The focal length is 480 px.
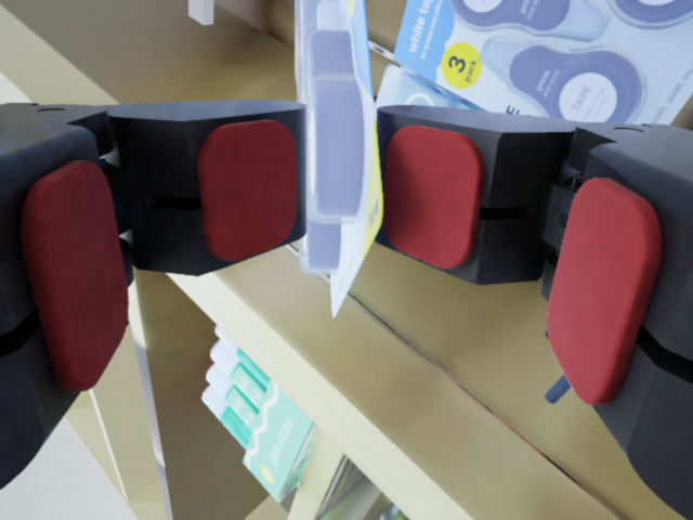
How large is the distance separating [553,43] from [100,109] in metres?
0.234

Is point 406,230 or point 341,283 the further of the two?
point 341,283

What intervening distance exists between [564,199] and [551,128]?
18 mm

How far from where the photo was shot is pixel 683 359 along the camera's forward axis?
0.065m

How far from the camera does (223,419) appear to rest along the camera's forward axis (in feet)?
1.285

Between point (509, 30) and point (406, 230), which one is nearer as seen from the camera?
point (406, 230)

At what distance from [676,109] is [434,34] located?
0.137 metres

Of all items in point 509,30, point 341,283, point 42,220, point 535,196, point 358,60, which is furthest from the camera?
point 509,30

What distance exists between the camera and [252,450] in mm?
369

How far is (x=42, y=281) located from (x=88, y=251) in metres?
0.013

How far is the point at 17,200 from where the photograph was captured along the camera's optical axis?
0.062m

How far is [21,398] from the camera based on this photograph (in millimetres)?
64

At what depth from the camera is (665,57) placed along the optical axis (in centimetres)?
22.7

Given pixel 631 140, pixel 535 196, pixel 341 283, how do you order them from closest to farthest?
pixel 631 140 < pixel 535 196 < pixel 341 283

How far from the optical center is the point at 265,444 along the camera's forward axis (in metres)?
0.354

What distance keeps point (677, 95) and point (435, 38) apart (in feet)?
0.438

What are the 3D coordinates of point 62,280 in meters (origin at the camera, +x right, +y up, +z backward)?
(-0.040, -0.003, -0.068)

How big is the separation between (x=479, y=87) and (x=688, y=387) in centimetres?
26.1

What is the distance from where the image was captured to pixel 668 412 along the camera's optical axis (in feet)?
0.208

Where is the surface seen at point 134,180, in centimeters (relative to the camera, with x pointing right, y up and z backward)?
(-5.0, 1.9, -11.3)

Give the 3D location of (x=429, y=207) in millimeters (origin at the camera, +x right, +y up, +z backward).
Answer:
(21, 13, -123)

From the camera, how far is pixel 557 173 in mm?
114

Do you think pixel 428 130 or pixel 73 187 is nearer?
pixel 73 187
